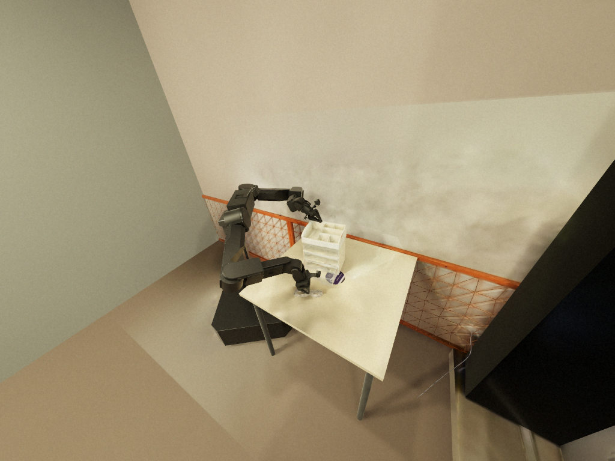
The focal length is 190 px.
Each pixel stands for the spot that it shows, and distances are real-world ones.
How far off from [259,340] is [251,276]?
3.377 ft

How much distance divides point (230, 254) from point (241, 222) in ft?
0.659

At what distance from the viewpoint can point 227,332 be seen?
1466 millimetres

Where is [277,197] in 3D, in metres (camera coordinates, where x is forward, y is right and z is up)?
(1.427, -0.219, 0.246)

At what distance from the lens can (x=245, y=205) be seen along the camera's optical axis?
1124mm

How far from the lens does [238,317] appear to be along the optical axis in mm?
1533

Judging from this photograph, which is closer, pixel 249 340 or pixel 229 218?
pixel 229 218

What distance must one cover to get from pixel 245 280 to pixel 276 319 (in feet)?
2.617

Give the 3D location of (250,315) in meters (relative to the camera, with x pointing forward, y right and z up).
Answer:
(1.539, -0.452, -0.677)

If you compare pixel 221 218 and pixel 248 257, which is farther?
pixel 248 257

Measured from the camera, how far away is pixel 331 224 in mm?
1192

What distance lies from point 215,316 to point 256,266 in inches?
39.91

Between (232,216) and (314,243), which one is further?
(314,243)

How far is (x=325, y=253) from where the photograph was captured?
1153 mm

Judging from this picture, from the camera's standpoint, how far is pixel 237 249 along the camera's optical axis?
0.913m

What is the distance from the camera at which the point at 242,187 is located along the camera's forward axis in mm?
1364

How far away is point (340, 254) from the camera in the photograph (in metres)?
1.143
